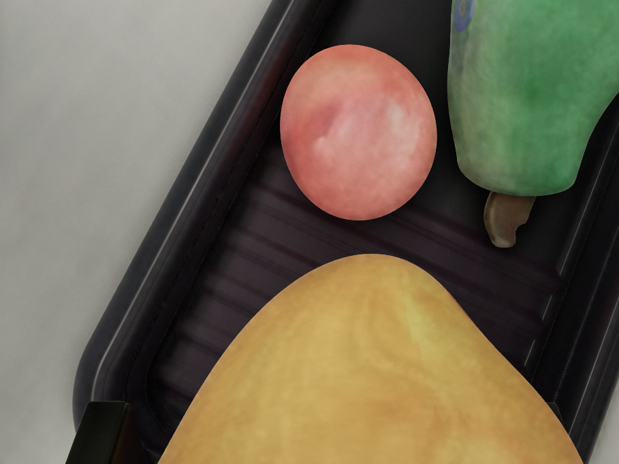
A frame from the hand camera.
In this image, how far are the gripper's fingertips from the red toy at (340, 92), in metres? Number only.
0.101

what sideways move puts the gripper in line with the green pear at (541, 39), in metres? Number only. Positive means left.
-0.064

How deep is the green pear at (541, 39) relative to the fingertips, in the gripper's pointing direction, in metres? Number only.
0.104

